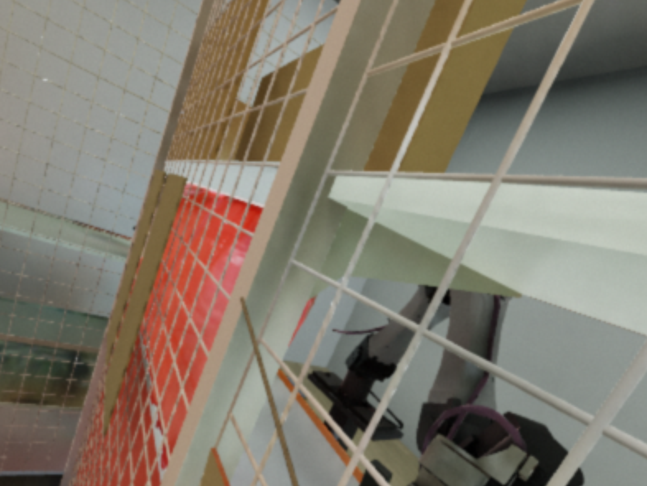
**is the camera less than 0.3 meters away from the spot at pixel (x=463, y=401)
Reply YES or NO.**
NO.

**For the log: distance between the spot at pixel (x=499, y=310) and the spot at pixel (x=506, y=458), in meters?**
About 0.246 meters.

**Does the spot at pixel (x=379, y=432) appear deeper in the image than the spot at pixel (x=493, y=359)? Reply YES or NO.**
YES.

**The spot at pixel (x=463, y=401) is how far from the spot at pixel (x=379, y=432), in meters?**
~0.319 meters

